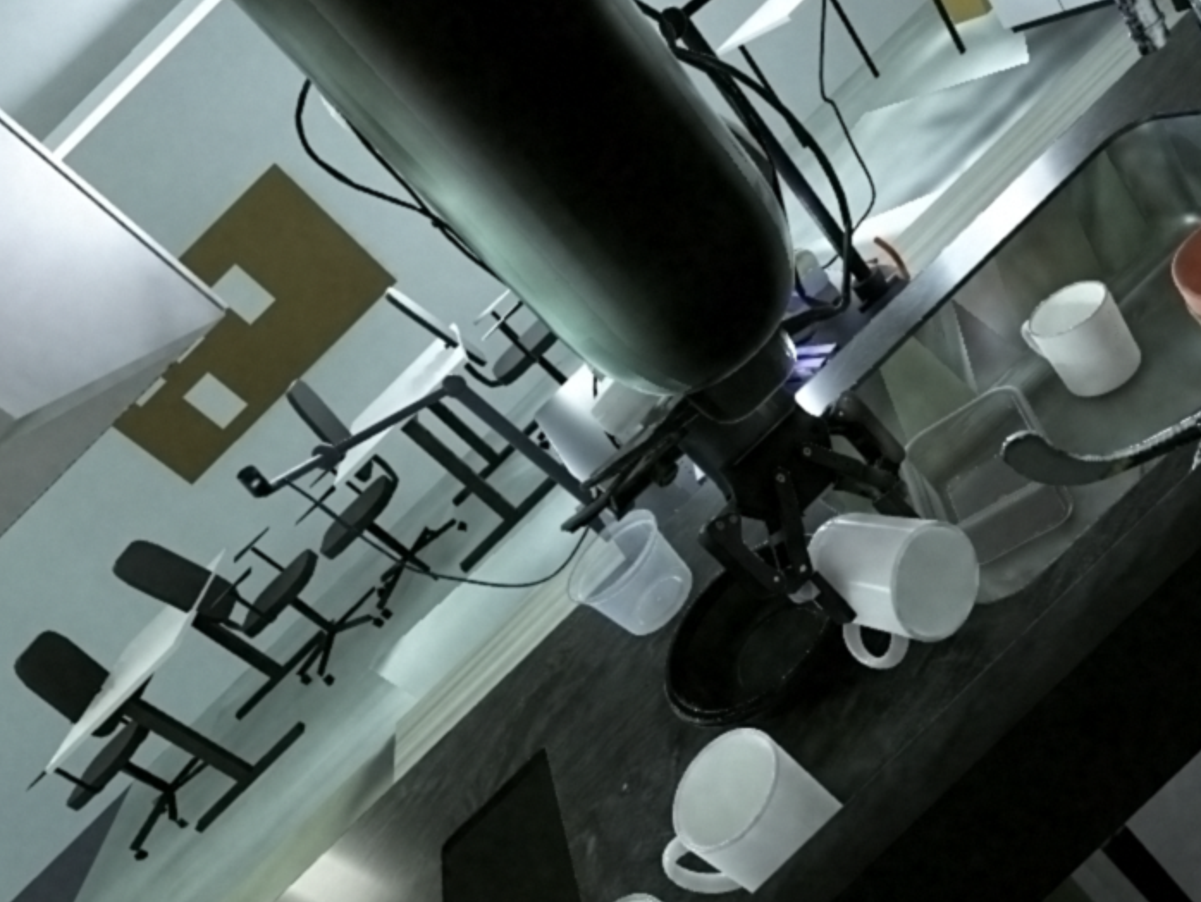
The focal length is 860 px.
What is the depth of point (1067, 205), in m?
0.922
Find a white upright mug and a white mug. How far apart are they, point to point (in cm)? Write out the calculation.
White upright mug: pixel (718, 806), depth ≈ 54.0 cm
White mug: pixel (868, 570), depth ≈ 49.8 cm
Offset across the image ≈ 17.4 cm
Depth offset = 54.0 - 49.8 = 4.2 cm
Distance = sqrt(offset across the image^2 + depth offset^2) = sqrt(17.4^2 + 4.2^2) = 17.9 cm
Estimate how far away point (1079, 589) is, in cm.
40.9
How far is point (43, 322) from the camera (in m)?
0.320
